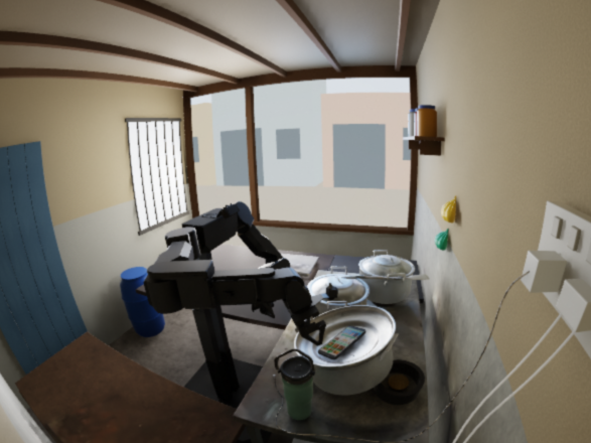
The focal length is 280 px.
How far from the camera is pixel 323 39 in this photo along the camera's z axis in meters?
1.663

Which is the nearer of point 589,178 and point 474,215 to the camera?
point 589,178

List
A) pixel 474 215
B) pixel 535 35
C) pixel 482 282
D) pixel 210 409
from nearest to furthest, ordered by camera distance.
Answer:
pixel 535 35
pixel 482 282
pixel 474 215
pixel 210 409

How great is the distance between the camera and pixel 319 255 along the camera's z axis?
2.369 m

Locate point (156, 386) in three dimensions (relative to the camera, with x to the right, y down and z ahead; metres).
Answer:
(-0.586, 0.694, 0.947)

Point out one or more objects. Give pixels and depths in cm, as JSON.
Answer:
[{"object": "domed lid", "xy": [386, 266], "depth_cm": 121.6}, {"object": "black smartphone", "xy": [342, 344], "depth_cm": 83.9}, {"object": "green cylindrical container", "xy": [300, 398], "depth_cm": 66.4}, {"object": "large aluminium pot", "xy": [383, 296], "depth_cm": 119.2}]

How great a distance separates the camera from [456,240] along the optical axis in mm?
1009

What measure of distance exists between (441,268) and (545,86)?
3.548 ft

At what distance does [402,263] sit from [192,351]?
195.0cm

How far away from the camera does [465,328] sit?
0.758 meters

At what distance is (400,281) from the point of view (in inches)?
45.88

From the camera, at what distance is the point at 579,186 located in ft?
0.849

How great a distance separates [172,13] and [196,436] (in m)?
1.822

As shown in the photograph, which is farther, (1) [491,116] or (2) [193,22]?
(2) [193,22]

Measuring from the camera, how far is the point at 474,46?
64.5cm

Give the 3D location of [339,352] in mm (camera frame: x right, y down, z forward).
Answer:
(136, 408, 802)

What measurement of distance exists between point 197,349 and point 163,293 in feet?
6.484

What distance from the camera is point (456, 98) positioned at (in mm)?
957
